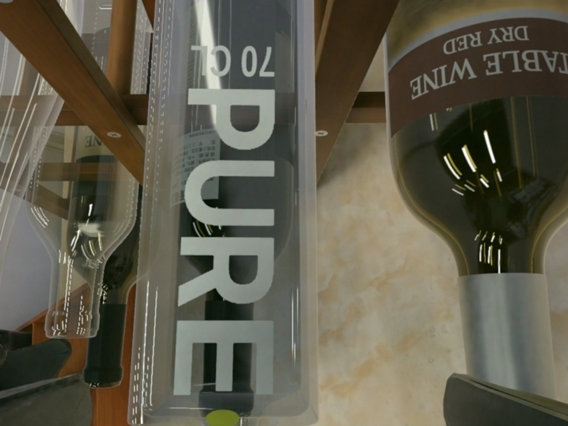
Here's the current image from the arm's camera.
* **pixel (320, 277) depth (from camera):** 32.2 centimetres.
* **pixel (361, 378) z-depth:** 28.6 centimetres.
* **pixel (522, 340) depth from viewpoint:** 14.8 centimetres.
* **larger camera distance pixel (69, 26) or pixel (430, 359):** Pixel (430, 359).
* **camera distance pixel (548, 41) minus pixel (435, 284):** -11.7 centimetres.
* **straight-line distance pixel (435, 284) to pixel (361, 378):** 7.6 centimetres.
